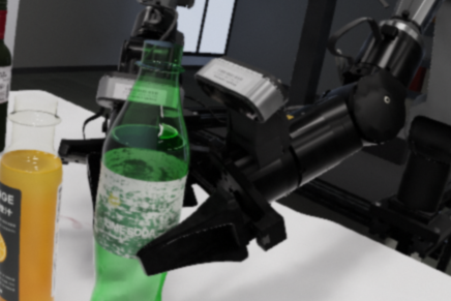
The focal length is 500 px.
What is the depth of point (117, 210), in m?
0.324
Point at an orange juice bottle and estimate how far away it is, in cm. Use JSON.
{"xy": [38, 174], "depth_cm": 34.9}
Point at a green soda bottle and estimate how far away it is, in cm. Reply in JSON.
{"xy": [141, 148], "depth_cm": 30.8}
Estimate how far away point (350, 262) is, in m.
0.615
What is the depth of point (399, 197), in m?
0.729
